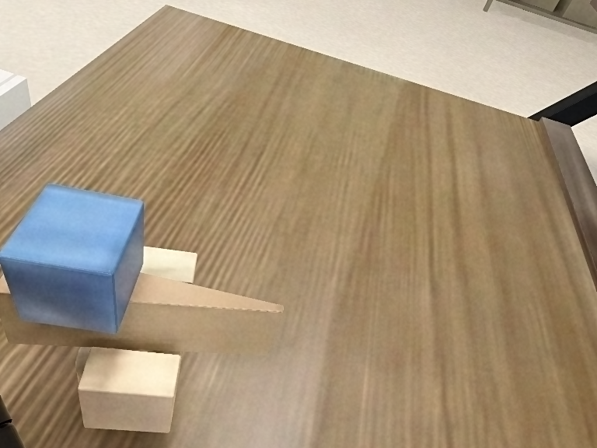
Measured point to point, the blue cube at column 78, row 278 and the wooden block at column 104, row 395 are 0.047 m apart.
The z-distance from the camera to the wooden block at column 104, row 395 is 0.148 m.
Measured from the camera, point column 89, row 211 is 0.134 m away.
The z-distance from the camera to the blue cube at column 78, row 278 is 0.123 m.
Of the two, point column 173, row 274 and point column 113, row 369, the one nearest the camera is point column 113, row 369.
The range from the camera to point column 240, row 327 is 0.168 m.
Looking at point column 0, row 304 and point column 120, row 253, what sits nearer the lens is point column 120, row 253.
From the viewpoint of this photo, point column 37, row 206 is 0.131 m away.
